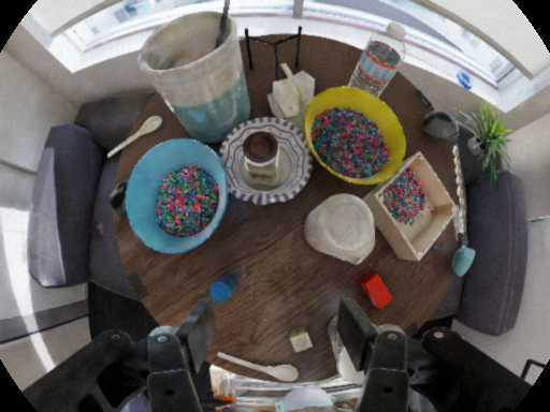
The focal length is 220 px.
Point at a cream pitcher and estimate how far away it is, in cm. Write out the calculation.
Location: (331, 225)
Edges: (331, 255), (354, 195)
Apparent size = √((354 - 331)² + (255 - 195)²) = 64 px
True size ≈ 7.8 cm
Distance from the camera = focal length · true size / apparent size = 220 · 7.8 / 64 = 26.8 cm
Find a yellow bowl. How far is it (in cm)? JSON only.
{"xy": [367, 147], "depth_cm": 34.1}
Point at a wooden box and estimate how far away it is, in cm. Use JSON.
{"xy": [418, 220], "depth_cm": 34.6}
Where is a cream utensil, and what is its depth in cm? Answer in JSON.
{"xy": [156, 122], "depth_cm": 37.2}
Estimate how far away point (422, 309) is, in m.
0.326
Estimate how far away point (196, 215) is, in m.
0.326
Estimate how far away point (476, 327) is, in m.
0.726
